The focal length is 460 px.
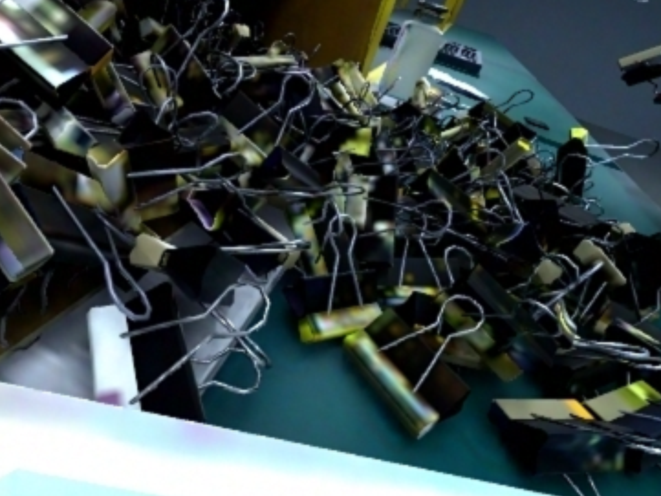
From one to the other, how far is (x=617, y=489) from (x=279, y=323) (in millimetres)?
135

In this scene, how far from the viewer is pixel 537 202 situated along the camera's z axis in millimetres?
253

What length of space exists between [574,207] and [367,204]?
0.119m

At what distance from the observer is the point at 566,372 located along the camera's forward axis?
0.224 metres

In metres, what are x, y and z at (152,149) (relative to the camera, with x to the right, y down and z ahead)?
(-0.055, -0.031, 0.131)

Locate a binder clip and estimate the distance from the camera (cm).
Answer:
[636, 61], 45.1 cm

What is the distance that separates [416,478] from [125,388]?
0.070 meters

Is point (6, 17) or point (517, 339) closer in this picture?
point (6, 17)

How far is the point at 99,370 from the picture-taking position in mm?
113

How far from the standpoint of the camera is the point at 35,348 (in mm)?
122

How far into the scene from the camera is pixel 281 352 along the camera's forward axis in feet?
0.606

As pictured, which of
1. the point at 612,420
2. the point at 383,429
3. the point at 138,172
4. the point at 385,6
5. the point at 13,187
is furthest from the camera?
the point at 385,6

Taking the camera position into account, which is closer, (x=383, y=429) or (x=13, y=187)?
(x=13, y=187)

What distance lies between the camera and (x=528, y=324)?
197 millimetres

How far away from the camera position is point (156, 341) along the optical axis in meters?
0.120

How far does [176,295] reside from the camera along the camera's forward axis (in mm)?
159

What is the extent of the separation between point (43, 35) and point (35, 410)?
0.103 metres

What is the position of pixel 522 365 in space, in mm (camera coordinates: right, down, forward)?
(71, 43, 199)
